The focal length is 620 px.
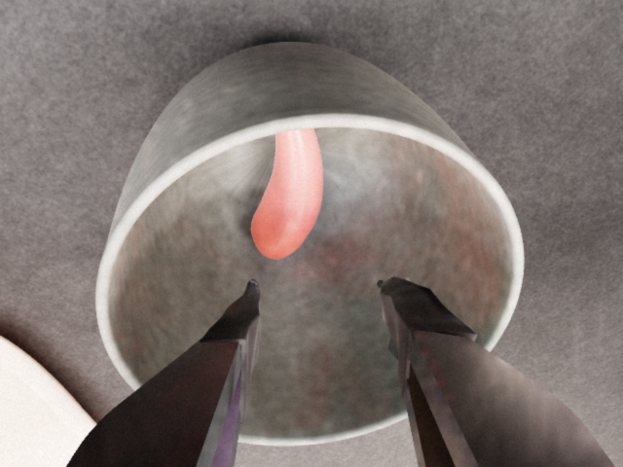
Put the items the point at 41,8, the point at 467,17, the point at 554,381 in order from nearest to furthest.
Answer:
1. the point at 41,8
2. the point at 467,17
3. the point at 554,381

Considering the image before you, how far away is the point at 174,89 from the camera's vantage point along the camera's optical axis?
217 millimetres

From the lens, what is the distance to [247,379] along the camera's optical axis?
0.465 feet

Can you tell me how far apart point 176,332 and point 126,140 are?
7.8 cm

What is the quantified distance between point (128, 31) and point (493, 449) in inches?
6.75

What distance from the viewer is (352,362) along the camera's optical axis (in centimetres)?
20.2

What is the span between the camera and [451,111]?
23.7 cm

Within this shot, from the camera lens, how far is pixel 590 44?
0.751 feet

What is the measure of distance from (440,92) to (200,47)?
8.9 centimetres

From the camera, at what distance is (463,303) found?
18.3cm

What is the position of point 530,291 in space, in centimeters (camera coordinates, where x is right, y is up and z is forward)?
(10.5, -2.8, 29.8)

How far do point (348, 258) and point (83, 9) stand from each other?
12.3 cm

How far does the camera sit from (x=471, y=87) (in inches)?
9.14

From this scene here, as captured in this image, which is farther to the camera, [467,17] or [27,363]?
[27,363]

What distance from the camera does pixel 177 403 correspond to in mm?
110

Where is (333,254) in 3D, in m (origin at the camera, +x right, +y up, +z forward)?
(0.008, -0.008, 0.235)

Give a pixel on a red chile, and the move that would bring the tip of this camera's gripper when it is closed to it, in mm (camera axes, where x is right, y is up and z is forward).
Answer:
(282,227), offset (-13, 17, 50)

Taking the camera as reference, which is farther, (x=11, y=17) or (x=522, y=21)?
(x=522, y=21)
